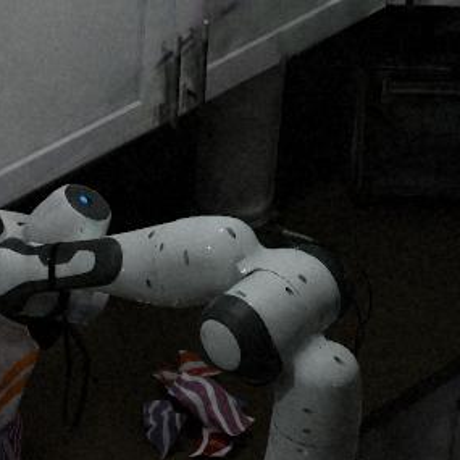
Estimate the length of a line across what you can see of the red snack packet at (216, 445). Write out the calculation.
True span ≈ 4.9 cm
Edges: (198, 440), (230, 450)
Span in the image = √((230 - 198)² + (450 - 440)²) = 34 px
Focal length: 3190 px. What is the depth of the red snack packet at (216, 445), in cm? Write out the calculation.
Distance from the camera = focal length · true span / span in the image = 3190 · 4.9 / 34 = 459.7 cm
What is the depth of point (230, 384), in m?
4.810
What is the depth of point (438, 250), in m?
5.087
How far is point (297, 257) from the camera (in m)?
3.923
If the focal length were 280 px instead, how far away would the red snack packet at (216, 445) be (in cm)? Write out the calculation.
Distance from the camera = focal length · true span / span in the image = 280 · 4.9 / 34 = 40.4 cm
